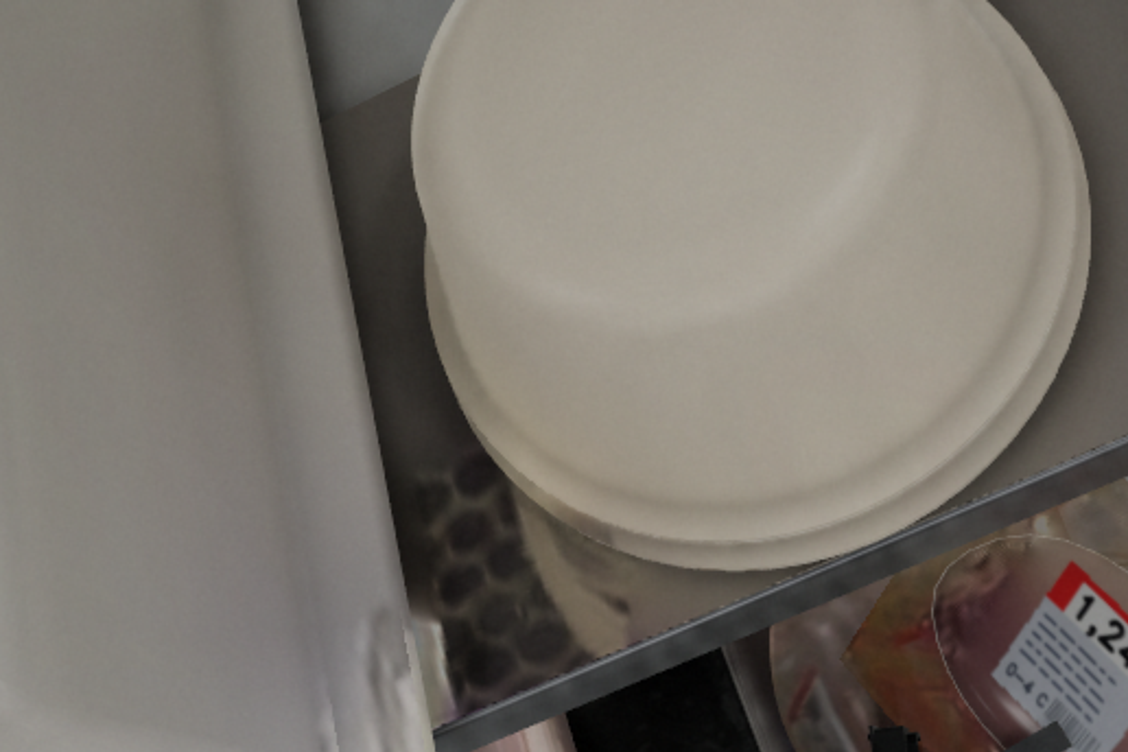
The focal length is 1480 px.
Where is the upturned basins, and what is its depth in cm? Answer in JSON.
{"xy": [849, 232], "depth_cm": 31.6}
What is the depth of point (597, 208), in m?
0.326
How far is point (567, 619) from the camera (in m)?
0.407
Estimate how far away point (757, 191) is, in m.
0.318
